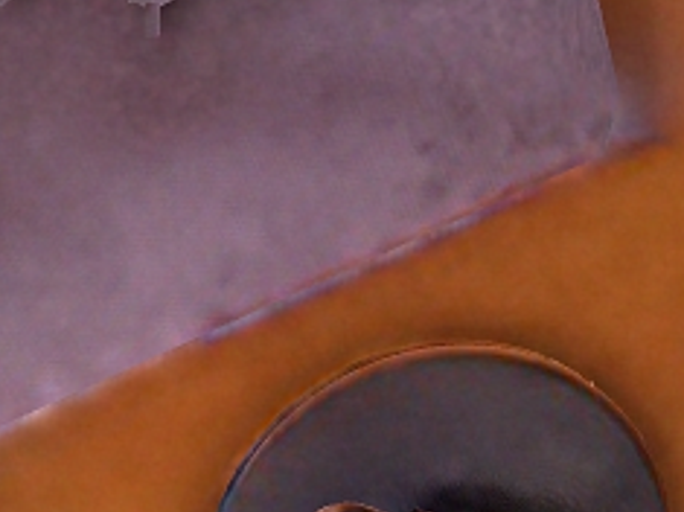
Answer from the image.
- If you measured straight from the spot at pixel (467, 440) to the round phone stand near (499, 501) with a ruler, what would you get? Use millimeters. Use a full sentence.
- Going straight from the spot at pixel (467, 440) to the round phone stand near (499, 501) covers 12 millimeters.
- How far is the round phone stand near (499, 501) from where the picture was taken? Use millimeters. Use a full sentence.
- The round phone stand near (499, 501) sits 318 millimeters from the camera.
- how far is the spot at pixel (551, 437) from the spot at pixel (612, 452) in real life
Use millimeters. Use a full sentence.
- The straight-line distance between the spot at pixel (612, 452) and the spot at pixel (551, 437) is 12 millimeters.
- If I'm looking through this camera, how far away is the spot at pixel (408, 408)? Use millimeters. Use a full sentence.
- The spot at pixel (408, 408) lies at roughly 312 millimeters from the camera.
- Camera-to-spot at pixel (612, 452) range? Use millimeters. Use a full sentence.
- Relative to the camera, the spot at pixel (612, 452) sits at a depth of 322 millimeters.
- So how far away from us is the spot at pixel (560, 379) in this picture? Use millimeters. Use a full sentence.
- Along the camera's viewing axis, the spot at pixel (560, 379) is 318 millimeters out.
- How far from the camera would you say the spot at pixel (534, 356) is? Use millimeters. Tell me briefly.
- The depth of the spot at pixel (534, 356) is 317 millimeters.
